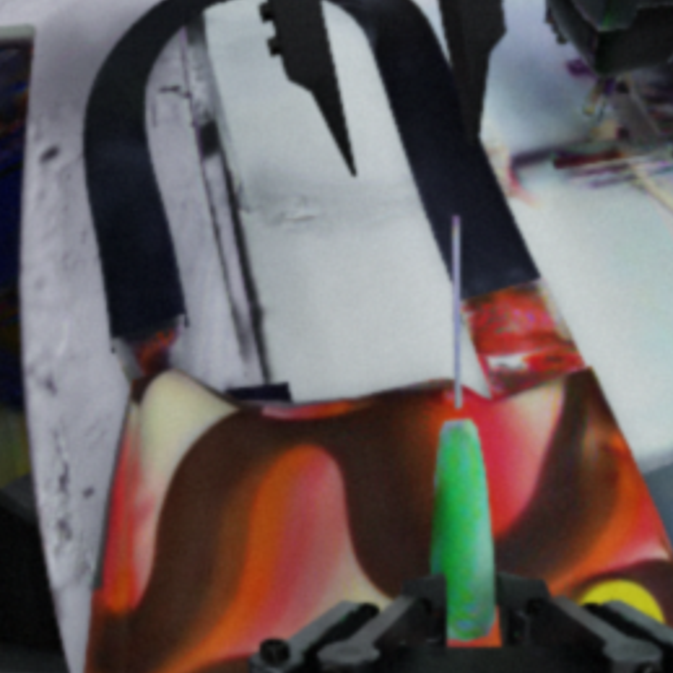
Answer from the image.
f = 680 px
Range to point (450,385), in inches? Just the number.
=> 13.8
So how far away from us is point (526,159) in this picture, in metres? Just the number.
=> 0.425
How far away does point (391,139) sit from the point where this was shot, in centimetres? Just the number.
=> 44.5
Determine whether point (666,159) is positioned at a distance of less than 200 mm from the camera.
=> No.
